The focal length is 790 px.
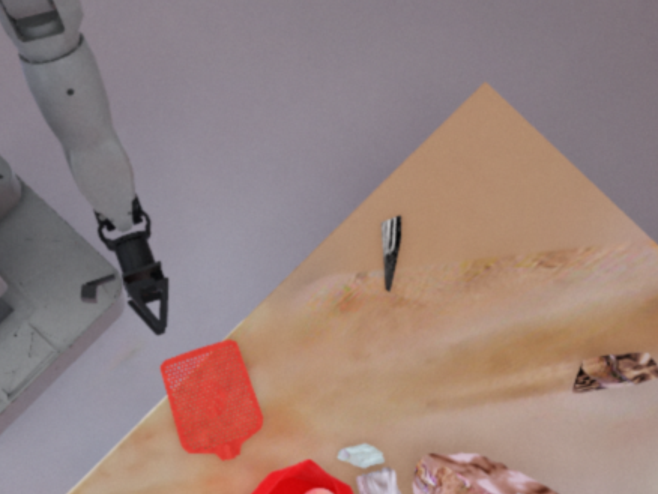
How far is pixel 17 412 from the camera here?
1.537 metres

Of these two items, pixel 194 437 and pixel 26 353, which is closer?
pixel 194 437

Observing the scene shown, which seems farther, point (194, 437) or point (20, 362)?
point (20, 362)

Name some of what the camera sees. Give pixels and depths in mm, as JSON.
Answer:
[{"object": "small brown block", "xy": [592, 377], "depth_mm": 1407}]

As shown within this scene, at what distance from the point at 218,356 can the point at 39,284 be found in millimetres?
435

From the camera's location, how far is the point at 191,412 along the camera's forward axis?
1261mm

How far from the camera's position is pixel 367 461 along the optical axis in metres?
1.257

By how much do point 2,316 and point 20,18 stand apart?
60.7 centimetres

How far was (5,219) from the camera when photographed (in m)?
1.501

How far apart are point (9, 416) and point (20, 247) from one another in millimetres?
332

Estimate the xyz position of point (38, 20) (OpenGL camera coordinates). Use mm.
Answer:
(-398, 310, -1048)

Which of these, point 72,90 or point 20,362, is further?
point 20,362

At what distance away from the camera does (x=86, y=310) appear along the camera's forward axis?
1493 millimetres

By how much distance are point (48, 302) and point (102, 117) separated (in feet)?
1.597

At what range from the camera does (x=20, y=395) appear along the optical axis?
56.42 inches

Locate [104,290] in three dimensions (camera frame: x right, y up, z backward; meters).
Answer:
(-0.437, -0.085, -1.508)

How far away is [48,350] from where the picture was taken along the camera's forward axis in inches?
57.57

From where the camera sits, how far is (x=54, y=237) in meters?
1.513
